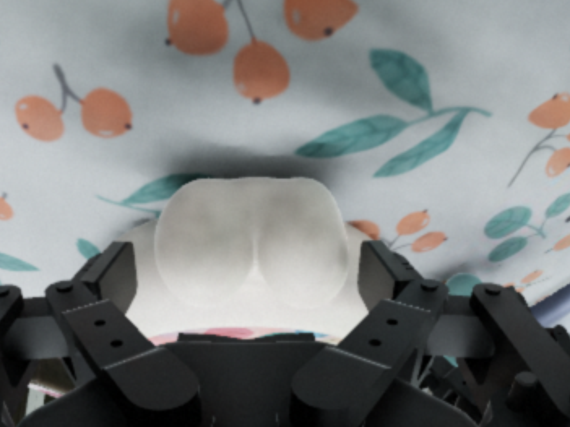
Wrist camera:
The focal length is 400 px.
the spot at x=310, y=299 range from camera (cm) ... 14
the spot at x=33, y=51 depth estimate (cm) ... 11
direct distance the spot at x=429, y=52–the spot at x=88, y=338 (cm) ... 13
